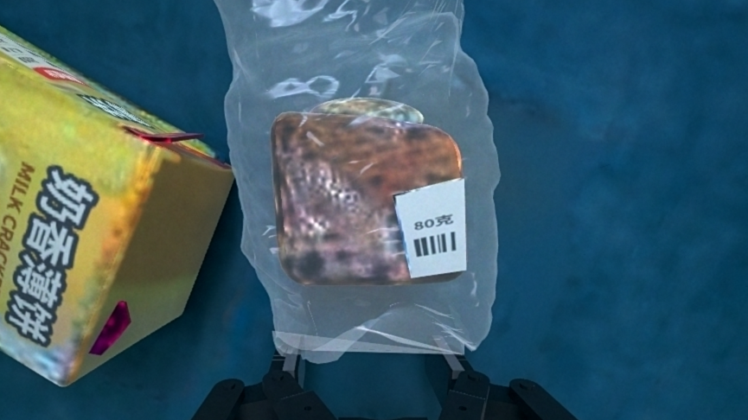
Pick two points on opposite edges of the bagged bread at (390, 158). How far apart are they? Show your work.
Actual size ≈ 9.3 cm
Edges: (236, 181), (494, 143)
Apparent size = √((494 - 236)² + (181 - 143)²) = 261 px
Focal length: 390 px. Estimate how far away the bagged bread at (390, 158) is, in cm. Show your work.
Depth = focal length · actual size / apparent size = 390 · 9.3 / 261 = 13.9 cm
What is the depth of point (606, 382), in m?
0.219
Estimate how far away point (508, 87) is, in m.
0.183
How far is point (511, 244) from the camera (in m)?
0.200
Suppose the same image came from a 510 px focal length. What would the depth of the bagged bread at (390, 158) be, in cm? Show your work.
Depth = focal length · actual size / apparent size = 510 · 9.3 / 261 = 18.2 cm
